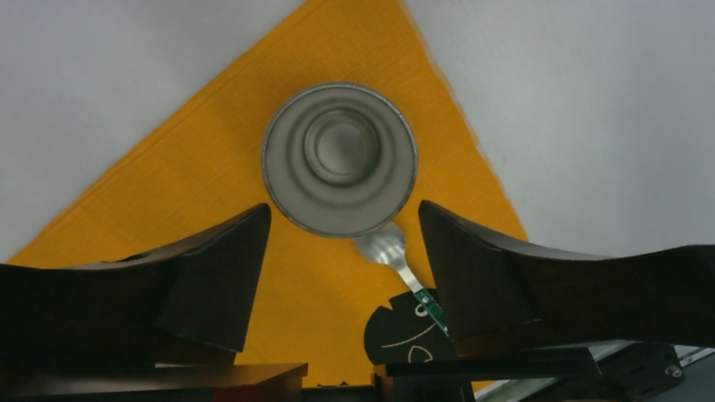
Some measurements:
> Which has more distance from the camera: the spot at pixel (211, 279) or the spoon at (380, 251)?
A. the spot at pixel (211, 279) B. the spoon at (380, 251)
B
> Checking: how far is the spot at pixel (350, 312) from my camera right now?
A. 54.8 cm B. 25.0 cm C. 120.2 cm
B
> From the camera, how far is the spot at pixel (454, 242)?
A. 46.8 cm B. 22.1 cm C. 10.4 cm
C
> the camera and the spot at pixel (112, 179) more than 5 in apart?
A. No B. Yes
B
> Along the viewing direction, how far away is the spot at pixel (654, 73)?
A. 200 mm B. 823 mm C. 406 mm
A
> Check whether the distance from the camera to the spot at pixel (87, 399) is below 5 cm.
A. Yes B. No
A
